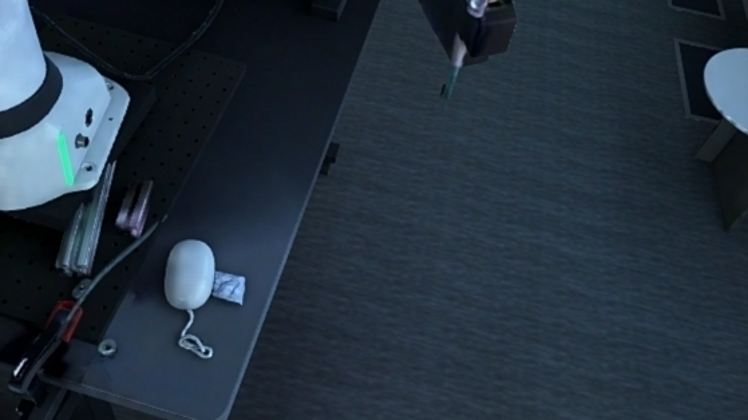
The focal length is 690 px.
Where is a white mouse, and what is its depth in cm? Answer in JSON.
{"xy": [181, 270], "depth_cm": 77.4}
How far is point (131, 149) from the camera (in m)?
0.898
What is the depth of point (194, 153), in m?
0.906
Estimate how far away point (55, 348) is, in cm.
73.2
